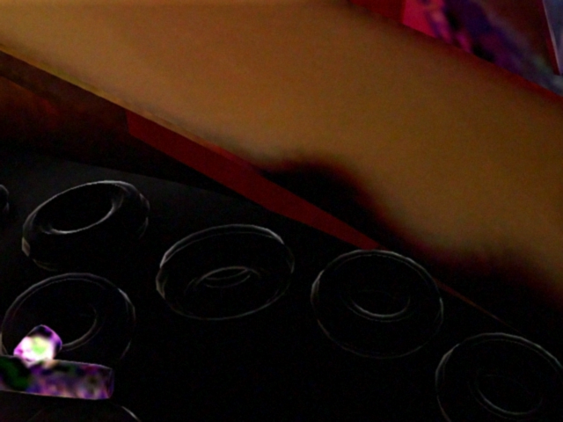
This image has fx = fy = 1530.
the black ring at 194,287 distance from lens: 55.8 cm
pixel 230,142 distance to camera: 66.3 cm
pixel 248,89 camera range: 69.2 cm
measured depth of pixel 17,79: 71.0 cm
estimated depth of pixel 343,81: 70.2 cm
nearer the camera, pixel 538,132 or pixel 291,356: pixel 291,356
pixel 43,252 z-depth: 60.5 cm
